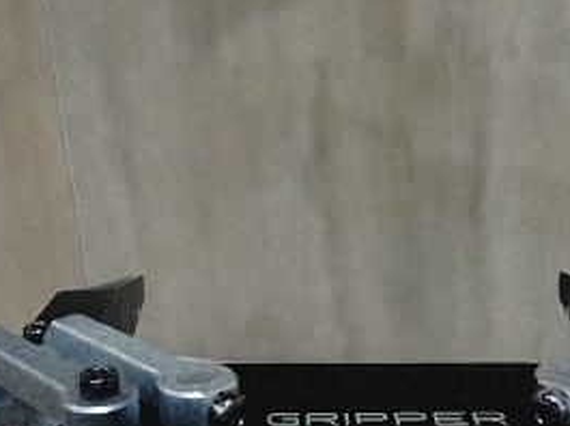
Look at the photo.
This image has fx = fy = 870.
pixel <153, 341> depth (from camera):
1.39 meters
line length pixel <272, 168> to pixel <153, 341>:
0.37 meters
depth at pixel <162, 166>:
1.27 meters
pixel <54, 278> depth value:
1.31 meters
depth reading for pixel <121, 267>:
1.36 meters
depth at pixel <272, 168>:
1.21 meters
